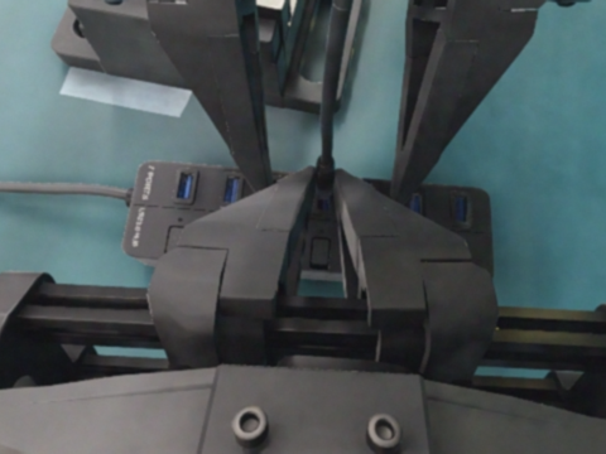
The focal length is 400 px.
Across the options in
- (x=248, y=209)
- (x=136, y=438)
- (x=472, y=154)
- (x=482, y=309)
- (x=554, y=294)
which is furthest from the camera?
(x=472, y=154)

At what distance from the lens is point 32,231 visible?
206 mm

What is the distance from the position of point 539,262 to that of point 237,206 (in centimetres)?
16.5

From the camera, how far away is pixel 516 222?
0.204m

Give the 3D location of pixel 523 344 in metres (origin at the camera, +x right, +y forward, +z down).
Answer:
(0.047, 0.083, 0.025)

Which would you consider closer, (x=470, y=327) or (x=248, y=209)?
(x=470, y=327)

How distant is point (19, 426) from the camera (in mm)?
63

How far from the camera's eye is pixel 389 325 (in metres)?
0.081

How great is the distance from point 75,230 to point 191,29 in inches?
5.40

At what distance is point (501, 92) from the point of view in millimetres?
227

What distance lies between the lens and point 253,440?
0.047 metres

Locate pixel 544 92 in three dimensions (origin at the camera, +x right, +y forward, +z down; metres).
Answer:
(0.141, 0.227, -0.078)

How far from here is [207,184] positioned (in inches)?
7.24

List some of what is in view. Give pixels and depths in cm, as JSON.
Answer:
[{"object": "black usb plug", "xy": [323, 187], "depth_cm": 15.7}, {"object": "dark grey usb cable", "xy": [327, 119], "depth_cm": 10.5}]

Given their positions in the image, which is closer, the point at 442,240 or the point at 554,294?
the point at 442,240

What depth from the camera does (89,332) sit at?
3.70 inches

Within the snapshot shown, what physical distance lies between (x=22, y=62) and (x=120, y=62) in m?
0.065

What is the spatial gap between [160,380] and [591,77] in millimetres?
278
